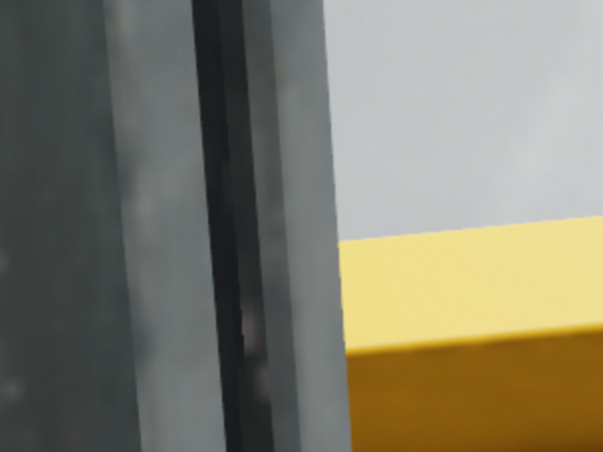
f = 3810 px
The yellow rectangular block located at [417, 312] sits 352 millimetres from the camera.
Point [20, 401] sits 170 millimetres from the camera.
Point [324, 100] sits 191 millimetres from the camera.
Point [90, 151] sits 164 millimetres from the camera.
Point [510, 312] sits 351 millimetres from the camera.
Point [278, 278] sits 187 millimetres from the camera.
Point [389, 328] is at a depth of 349 millimetres.
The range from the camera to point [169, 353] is 171 millimetres.
